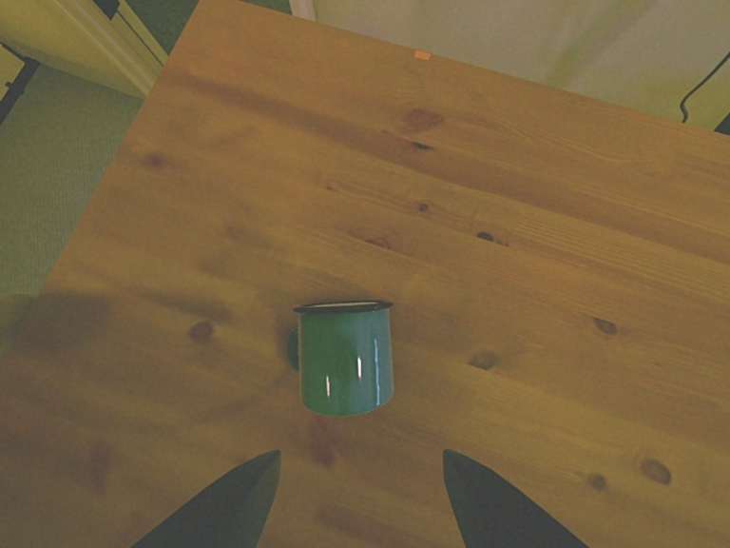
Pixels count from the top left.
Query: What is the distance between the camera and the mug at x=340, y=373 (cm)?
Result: The camera is separated from the mug at x=340, y=373 by 16.1 cm.
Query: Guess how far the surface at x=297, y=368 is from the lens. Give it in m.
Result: The surface at x=297, y=368 is at a depth of 0.227 m.
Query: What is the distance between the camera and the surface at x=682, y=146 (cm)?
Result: From where the picture was taken, the surface at x=682, y=146 is about 27.7 cm away.
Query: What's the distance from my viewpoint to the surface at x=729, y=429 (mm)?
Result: The distance between the lens and the surface at x=729, y=429 is 230 mm.
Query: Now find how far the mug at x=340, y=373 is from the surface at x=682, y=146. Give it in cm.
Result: The distance separating the surface at x=682, y=146 and the mug at x=340, y=373 is roughly 48.0 cm.
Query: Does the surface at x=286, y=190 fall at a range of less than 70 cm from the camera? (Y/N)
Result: Y.
